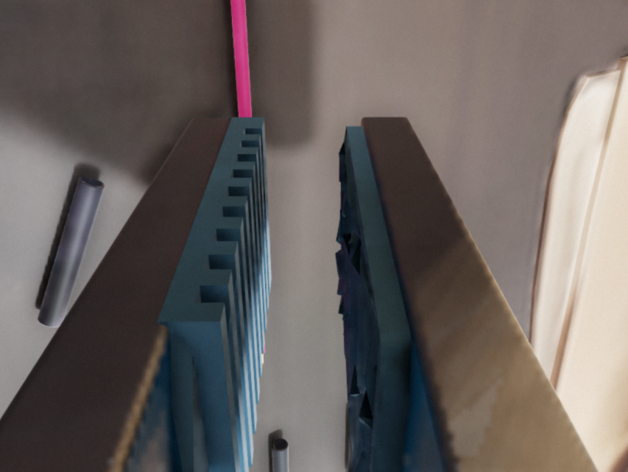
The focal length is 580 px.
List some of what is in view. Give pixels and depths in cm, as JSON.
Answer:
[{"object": "dark grey tube", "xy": [281, 459], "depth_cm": 12.6}]

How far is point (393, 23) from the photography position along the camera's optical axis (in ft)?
0.31

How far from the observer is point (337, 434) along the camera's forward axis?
0.14 meters

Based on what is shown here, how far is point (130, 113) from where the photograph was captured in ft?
0.26

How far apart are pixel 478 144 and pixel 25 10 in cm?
8.6

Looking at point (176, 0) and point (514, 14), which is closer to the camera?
point (176, 0)

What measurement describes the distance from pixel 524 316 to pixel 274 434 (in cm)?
7.8

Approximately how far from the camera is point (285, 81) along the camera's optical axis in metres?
0.09

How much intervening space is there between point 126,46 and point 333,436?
0.334 ft

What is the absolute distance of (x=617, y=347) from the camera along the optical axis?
0.19 m

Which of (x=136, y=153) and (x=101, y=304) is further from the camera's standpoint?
(x=136, y=153)

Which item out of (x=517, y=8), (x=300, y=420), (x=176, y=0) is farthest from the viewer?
(x=300, y=420)

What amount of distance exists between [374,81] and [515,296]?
82mm

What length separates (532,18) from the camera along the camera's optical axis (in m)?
0.11

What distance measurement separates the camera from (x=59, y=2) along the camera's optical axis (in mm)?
70

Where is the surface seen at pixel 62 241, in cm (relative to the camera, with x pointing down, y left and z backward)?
(0.1, 3.5, -8.1)

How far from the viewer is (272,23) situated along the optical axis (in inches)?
3.35

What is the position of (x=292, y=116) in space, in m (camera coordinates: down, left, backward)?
(-0.019, 0.003, -0.094)
